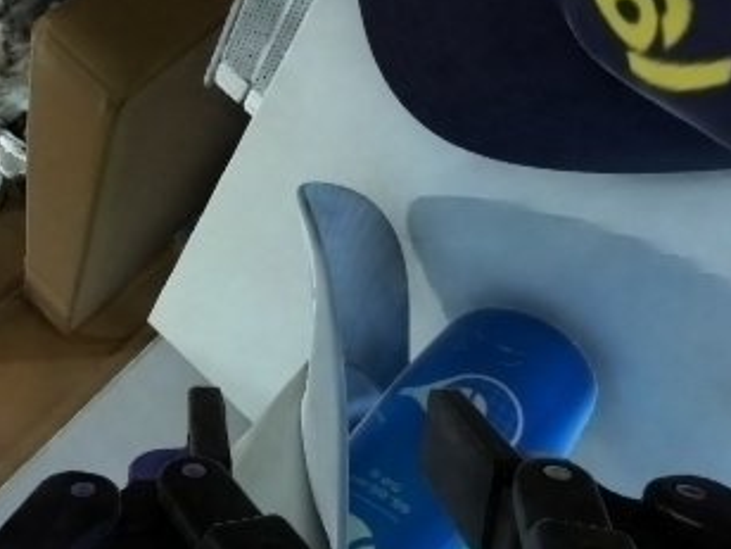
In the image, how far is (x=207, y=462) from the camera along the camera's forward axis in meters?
0.120

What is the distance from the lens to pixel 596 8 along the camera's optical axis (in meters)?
0.188

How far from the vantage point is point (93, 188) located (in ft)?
2.313

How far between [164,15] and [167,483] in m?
0.604

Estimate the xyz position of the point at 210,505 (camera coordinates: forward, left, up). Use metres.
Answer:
(0.108, 0.024, -0.035)

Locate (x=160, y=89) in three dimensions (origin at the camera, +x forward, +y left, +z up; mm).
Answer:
(646, 187, 166)

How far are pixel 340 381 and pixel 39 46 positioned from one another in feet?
1.724

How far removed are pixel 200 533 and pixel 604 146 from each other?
18.1cm

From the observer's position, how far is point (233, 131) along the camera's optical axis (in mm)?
1033

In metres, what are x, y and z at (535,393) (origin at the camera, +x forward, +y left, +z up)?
(0.313, -0.062, -0.048)

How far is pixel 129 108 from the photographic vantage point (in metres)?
0.612

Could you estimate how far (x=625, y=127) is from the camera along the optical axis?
22.9 cm

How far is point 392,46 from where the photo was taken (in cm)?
24.7

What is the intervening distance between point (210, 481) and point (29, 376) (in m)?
1.131

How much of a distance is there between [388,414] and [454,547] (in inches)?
2.29

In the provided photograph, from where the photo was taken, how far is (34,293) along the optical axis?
1.058m

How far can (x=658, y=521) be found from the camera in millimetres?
129
